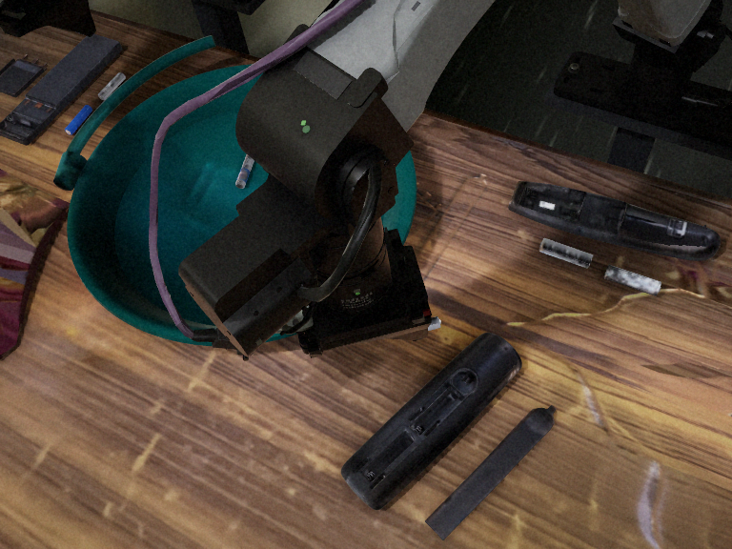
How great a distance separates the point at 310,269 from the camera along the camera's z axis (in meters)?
0.400

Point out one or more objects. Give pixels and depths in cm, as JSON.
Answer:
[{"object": "long remote back cover", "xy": [462, 495], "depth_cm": 53.5}, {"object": "black remote", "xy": [440, 404], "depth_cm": 57.0}, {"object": "battery", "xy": [622, 274], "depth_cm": 61.9}]

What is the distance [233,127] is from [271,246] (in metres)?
0.440

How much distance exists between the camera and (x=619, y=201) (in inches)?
26.09

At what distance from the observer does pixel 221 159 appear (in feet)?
2.442

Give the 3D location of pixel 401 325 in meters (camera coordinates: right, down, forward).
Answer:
(0.027, 0.038, 0.498)

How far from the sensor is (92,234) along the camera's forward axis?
67.6cm

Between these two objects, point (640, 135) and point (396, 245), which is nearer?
point (396, 245)

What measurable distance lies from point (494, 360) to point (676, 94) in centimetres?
35.2

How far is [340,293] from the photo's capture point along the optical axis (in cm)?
44.8

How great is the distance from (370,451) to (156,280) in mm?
218

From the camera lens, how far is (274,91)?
13.57 inches

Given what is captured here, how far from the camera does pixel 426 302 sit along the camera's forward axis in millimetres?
490

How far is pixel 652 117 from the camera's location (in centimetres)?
70.4

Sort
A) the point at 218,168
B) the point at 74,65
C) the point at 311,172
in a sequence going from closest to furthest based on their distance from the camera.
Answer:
the point at 311,172 → the point at 218,168 → the point at 74,65

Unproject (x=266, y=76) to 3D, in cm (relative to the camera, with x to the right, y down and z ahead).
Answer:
(-5.2, -10.4, 34.9)

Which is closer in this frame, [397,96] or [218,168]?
[397,96]

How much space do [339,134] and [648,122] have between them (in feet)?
1.667
